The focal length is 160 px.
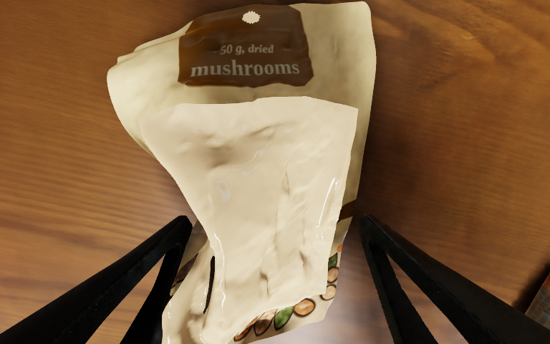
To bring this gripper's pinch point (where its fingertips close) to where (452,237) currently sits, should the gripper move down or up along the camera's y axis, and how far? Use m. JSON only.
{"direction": "down", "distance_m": 0.023}

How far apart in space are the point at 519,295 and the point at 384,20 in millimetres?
258

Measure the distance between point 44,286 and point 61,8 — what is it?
0.222 meters

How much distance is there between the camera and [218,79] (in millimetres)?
74

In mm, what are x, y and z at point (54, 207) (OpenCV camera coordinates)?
(-174, 28, 130)

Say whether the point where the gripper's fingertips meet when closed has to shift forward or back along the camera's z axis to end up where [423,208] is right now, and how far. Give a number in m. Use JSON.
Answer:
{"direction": "forward", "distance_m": 0.027}

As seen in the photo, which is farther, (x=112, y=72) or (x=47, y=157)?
(x=47, y=157)

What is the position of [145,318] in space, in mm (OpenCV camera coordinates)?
(-60, 68, 76)

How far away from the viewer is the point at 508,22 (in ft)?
0.330

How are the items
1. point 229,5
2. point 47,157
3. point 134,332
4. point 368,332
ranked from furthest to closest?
point 368,332 > point 47,157 > point 229,5 > point 134,332

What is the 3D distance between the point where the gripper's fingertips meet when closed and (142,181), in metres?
0.106

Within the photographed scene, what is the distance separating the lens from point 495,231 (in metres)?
0.133

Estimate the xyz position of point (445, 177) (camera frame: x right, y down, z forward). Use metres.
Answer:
(0.127, 0.004, 0.123)

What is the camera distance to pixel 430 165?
0.121 metres

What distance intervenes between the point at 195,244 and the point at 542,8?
0.242 metres

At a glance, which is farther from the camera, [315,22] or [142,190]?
[142,190]

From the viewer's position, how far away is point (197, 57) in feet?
0.261

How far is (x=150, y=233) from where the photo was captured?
0.135 metres

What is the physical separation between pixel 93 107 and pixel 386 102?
200mm

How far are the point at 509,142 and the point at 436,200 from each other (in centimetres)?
6.1

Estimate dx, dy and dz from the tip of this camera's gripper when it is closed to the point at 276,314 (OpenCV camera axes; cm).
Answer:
(0.0, 7.2, 1.7)

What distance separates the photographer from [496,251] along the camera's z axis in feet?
0.449

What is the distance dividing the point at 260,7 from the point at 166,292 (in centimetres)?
15.8

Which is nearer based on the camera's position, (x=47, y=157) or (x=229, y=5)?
(x=229, y=5)

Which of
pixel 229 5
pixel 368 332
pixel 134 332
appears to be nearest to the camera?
pixel 134 332

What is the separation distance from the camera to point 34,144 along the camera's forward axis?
4.68 inches

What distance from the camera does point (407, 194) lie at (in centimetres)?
12.6
